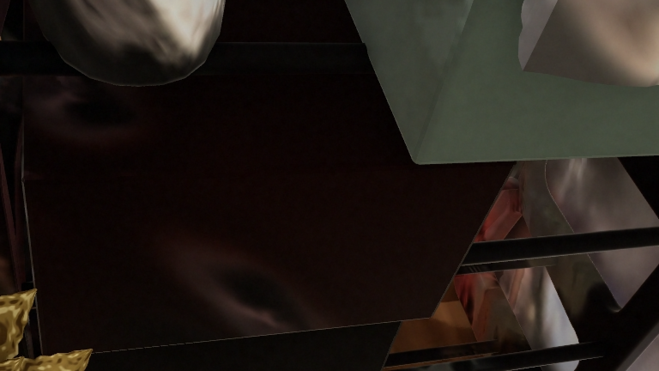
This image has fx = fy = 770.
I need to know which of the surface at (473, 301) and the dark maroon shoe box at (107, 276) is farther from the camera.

The surface at (473, 301).

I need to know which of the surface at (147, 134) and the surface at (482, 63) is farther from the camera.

The surface at (147, 134).

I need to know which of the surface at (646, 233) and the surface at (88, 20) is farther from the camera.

The surface at (646, 233).

